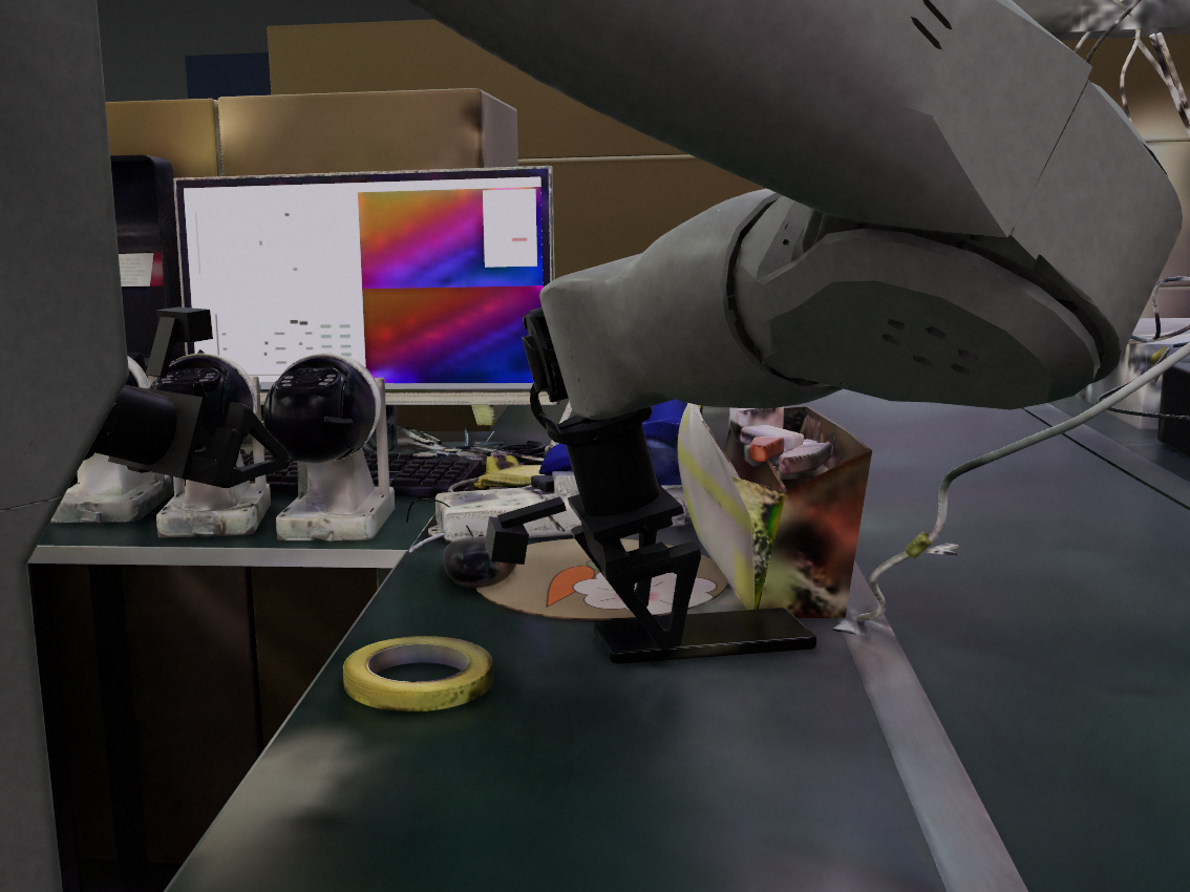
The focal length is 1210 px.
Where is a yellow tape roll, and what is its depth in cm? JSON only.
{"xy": [454, 688], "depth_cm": 80.8}
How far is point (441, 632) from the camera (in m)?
0.953
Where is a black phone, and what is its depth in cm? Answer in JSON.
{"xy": [712, 628], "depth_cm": 92.0}
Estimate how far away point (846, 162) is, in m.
0.360
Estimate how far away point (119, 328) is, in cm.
56.2
